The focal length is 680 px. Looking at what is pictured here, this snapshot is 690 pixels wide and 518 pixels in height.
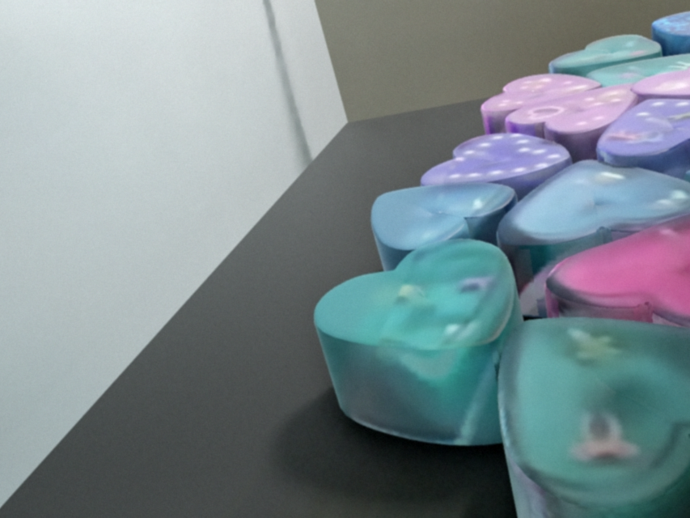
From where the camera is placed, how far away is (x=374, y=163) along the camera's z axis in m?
0.28

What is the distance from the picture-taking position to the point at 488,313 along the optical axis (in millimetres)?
121

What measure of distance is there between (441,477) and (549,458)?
0.04 meters

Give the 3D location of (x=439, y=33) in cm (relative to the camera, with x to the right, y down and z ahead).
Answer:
(5.9, -13.9, 42.1)

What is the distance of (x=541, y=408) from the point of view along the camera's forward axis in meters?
0.10

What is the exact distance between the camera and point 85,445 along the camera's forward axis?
159 millimetres

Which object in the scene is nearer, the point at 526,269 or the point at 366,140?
the point at 526,269

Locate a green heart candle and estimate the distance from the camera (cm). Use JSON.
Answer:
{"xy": [441, 329], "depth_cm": 12.1}

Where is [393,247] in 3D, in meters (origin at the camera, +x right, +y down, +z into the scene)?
(0.011, -0.003, 0.159)

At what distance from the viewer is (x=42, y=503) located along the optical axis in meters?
0.14

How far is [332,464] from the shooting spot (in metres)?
0.13

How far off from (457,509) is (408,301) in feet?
0.13

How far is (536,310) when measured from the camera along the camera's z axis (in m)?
0.15

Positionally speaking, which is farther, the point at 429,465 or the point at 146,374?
the point at 146,374

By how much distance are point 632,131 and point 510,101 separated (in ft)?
0.22

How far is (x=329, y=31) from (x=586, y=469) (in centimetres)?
39.7

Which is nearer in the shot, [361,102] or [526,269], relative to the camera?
[526,269]

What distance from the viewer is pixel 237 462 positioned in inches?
5.49
